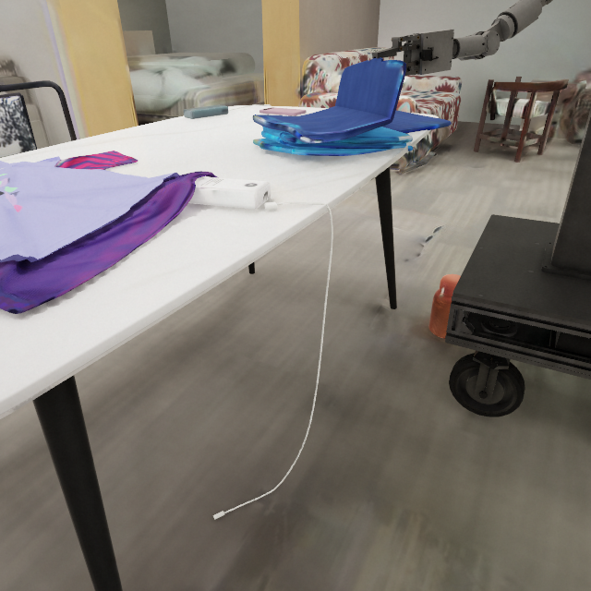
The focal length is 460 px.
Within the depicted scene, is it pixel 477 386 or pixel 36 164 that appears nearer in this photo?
pixel 36 164

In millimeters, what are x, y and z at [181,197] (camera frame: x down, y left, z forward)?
(-158, 183, 742)

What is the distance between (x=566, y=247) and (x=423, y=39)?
1.973 ft

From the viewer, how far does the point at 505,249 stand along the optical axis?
4.097 feet

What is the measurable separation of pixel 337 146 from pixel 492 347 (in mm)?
585

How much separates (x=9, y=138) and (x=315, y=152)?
1324 millimetres

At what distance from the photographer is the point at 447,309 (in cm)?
155.3

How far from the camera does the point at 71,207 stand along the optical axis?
74.3 cm

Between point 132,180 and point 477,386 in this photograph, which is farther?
point 477,386

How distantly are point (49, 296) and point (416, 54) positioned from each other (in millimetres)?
1016

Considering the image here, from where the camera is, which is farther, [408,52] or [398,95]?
[408,52]

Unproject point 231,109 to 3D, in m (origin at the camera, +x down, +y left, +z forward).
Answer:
(-0.679, 0.234, 1.684)

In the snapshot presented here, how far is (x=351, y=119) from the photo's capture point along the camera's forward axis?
1.063 m

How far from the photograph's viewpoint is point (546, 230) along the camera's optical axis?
135.6cm

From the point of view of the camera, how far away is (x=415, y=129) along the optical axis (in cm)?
126.0

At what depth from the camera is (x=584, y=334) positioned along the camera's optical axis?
95.8cm

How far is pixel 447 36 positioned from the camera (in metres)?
1.123
